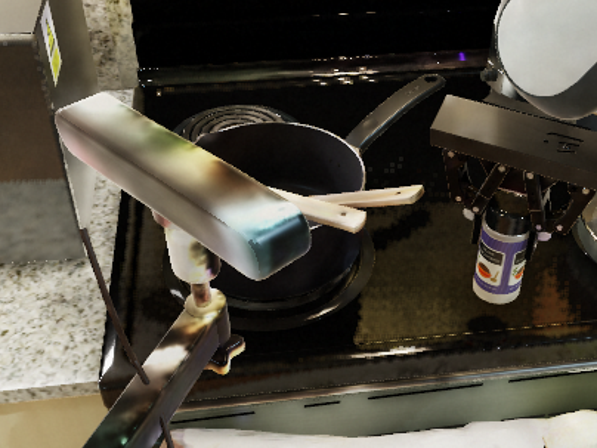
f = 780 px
The spot at (593, 182) — depth? Give it in mm. Leave out the unit.
558

Which one is more in the foreground, the spot at (525, 293) or the wooden spoons at (415, 194)?
wooden spoons at (415, 194)

What distance separates the small spice jar at (501, 272) from the spot at (593, 182)? Give it in mm. Leave out the unit.
202

What distance separates the small spice jar at (501, 272) from the camera? Give it in mm. Leave out the unit.
744

Between the spot at (210, 117) and the spot at (152, 258), what's closest to the camera?
spot at (152, 258)

Is the spot at (535, 157) further back in the scene than the spot at (9, 312)? Yes or no?
No

How far away from the viewer does the spot at (401, 77) sit? Give it in mm. Leave out the unit.
1187

how far is it the wooden spoons at (415, 194) to the spot at (535, 157)
Give it in mm. Leave out the unit.
162

